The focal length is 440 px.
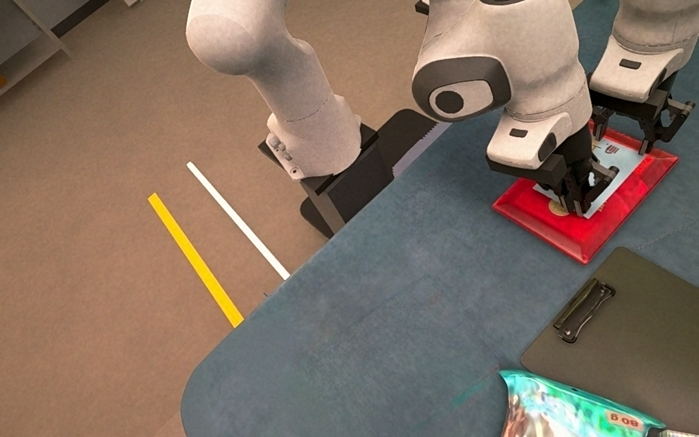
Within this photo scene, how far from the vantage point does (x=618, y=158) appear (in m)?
0.670

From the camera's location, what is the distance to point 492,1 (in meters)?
0.424

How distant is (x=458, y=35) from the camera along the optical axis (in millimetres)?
462

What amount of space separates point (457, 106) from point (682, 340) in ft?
1.301

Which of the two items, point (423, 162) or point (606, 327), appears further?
point (423, 162)

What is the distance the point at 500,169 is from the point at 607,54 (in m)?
0.182

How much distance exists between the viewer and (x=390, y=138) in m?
1.607

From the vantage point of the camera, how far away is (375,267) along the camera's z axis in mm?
717

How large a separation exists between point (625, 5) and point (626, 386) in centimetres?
44.1

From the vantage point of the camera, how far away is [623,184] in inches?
25.54

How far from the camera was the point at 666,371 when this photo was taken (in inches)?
20.54

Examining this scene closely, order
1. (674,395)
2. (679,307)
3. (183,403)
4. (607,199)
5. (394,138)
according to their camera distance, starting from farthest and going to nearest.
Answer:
(394,138) → (183,403) → (607,199) → (679,307) → (674,395)

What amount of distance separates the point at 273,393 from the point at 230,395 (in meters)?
0.073

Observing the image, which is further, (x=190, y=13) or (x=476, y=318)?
(x=476, y=318)

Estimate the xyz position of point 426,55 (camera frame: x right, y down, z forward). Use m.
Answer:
(0.087, -0.183, 0.493)

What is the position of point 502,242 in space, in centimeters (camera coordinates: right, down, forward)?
(23.4, 3.7, 67.2)

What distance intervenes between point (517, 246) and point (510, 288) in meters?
0.068

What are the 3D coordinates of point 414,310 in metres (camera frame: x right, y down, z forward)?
(0.097, 0.138, 0.659)

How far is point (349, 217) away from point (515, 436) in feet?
1.711

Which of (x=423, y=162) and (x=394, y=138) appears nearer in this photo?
(x=423, y=162)

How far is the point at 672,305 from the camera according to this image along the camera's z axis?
1.822ft

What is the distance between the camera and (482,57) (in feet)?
1.494

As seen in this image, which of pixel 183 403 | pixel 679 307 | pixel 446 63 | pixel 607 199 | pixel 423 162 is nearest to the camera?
pixel 446 63
